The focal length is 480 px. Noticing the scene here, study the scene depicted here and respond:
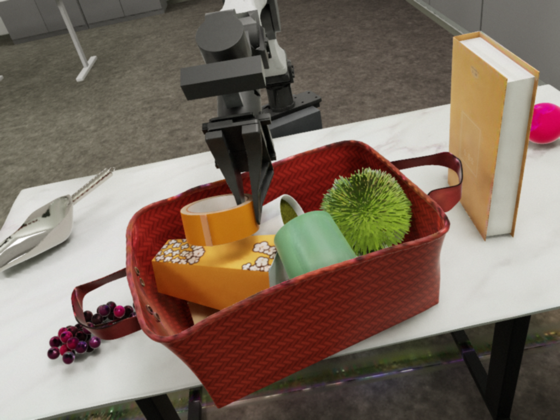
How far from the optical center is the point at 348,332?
60.4 cm

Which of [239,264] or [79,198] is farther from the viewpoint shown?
[79,198]

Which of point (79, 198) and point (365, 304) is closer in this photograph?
point (365, 304)

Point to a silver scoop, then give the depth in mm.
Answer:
(41,225), 939 mm

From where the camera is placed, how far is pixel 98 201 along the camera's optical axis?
1.024 metres

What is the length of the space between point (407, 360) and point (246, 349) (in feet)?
3.215

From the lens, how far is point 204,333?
491mm

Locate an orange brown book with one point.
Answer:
(487, 193)

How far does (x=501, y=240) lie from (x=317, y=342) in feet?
1.122

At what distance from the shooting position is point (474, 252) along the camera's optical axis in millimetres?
717

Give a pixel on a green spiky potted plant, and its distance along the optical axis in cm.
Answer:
[372, 206], 59.1 cm

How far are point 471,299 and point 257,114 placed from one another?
0.379m

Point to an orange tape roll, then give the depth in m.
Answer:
[212, 222], 0.559 m

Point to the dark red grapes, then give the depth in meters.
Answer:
[83,340], 0.687 meters

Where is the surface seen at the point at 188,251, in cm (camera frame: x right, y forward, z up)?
(-12.0, 62.9, -5.5)

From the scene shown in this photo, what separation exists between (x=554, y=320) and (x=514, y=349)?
497 millimetres

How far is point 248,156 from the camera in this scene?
0.561 meters

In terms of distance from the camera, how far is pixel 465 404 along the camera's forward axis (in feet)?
4.124

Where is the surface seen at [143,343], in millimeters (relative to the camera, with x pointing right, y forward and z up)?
(-196, 687, -192)

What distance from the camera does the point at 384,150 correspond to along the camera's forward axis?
0.990 metres

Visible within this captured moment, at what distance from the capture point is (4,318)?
0.781m

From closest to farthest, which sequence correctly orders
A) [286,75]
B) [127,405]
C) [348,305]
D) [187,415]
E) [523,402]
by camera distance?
[348,305] → [286,75] → [523,402] → [187,415] → [127,405]
